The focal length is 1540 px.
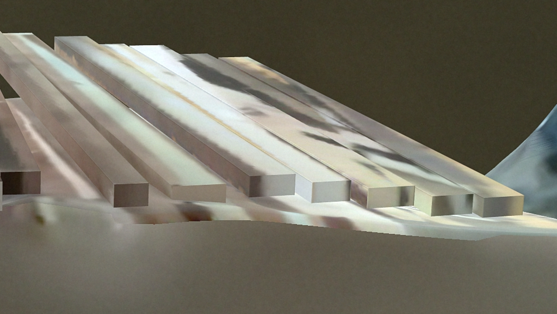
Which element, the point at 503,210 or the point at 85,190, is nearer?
the point at 85,190

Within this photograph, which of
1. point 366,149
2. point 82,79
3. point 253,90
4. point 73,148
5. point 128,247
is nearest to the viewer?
point 128,247

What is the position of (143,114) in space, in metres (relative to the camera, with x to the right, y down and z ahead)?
(-0.060, -0.019, 0.683)

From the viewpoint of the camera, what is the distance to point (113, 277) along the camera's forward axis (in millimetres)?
509

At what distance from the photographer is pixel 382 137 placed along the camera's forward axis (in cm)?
69.2

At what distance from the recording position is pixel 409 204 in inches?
23.21

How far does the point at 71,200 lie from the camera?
51.9 cm

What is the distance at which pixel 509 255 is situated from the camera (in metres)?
0.559

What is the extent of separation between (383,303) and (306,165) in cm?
7.3

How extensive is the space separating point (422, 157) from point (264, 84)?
0.517ft

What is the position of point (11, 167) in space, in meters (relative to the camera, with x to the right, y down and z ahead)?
(-0.092, 0.003, 0.527)

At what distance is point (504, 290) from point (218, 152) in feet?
0.397

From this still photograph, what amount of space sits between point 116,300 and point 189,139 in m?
0.127

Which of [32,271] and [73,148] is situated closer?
[32,271]

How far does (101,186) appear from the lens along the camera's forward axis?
0.529 meters

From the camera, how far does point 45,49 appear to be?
2.605 ft

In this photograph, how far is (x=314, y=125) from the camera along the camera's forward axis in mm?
703
